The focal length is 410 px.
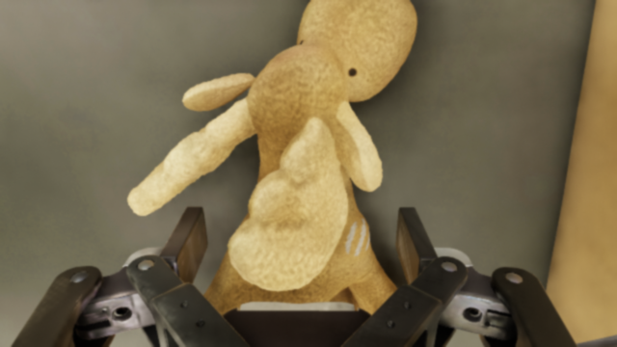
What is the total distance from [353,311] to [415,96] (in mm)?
116

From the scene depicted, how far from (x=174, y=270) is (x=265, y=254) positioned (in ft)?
0.114

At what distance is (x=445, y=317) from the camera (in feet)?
0.445

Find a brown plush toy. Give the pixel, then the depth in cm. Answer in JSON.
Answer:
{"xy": [312, 259], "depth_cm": 14.7}

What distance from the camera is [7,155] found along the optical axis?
8.26 inches

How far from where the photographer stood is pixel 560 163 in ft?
0.687

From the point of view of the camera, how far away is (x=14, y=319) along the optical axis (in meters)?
0.258

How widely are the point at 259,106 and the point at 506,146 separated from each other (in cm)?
13.4

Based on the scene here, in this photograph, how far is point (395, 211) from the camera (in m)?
0.222

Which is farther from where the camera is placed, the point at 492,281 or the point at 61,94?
the point at 61,94

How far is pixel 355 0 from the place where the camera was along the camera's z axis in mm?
147

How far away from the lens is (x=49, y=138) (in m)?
0.206

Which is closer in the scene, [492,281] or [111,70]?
[492,281]

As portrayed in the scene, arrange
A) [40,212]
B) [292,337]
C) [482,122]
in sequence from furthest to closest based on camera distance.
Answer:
1. [40,212]
2. [482,122]
3. [292,337]

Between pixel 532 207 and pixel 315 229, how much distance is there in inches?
5.51

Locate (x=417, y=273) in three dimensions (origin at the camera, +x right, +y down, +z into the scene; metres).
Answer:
(0.039, 0.036, 0.145)

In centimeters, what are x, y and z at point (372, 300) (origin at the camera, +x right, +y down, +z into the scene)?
(3.4, 6.7, 21.4)

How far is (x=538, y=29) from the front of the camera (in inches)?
7.16
